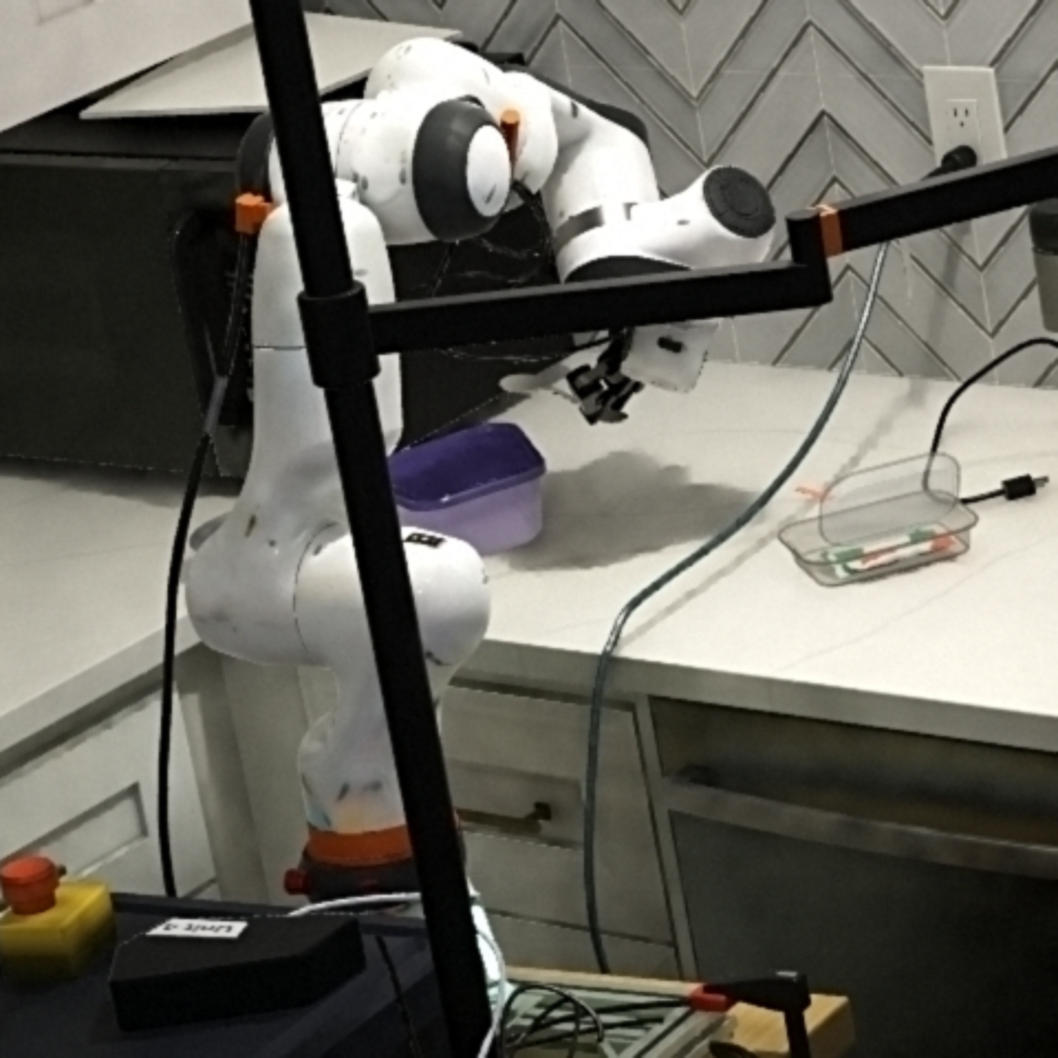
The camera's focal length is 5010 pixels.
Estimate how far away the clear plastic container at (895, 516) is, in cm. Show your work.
True size ≈ 15.0 cm
Opposite edges: (784, 545), (958, 500)
Size in pixels = √((958 − 784)² + (545 − 500)²) = 180 px
Depth = focal length × true size ÷ size in pixels = 5010 × 15.0 ÷ 180 = 417.5 cm
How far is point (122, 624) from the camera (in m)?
4.374
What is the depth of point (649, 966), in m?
4.223
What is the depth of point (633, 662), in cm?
407.0
